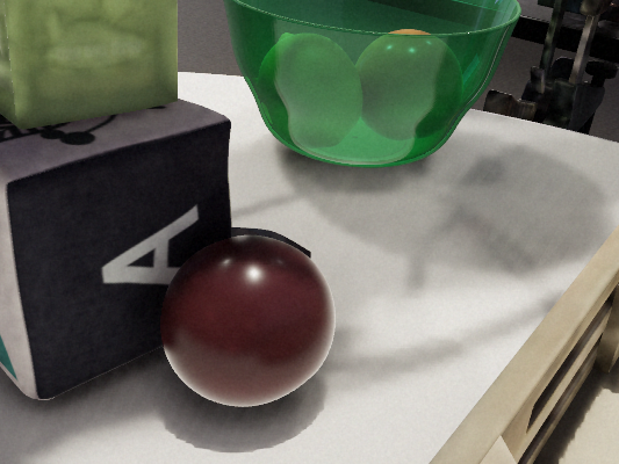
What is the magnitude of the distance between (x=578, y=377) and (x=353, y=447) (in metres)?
0.078

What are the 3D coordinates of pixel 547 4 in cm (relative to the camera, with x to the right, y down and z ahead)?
(18.7, -17.9, 59.9)

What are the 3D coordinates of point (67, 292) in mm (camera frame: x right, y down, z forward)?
(-70, 18, 223)

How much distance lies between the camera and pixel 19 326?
22.1 cm

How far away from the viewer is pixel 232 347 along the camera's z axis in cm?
21.7

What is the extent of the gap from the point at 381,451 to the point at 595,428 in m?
0.067

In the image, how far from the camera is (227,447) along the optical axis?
0.749 ft

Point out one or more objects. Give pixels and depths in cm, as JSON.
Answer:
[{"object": "dark fruit", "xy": [229, 313], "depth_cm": 21.7}]

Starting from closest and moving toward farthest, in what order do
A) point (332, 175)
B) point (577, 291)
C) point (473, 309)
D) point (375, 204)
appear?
point (577, 291), point (473, 309), point (375, 204), point (332, 175)

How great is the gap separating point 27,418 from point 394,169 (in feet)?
0.764

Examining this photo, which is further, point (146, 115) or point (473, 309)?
point (473, 309)

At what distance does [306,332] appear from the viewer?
0.224 metres

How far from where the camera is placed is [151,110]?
247mm

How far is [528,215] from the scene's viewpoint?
1.212 ft

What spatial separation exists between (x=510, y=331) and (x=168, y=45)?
161 mm

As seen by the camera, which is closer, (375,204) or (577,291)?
(577,291)

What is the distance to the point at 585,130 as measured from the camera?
24.52 inches

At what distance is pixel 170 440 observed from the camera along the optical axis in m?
0.229
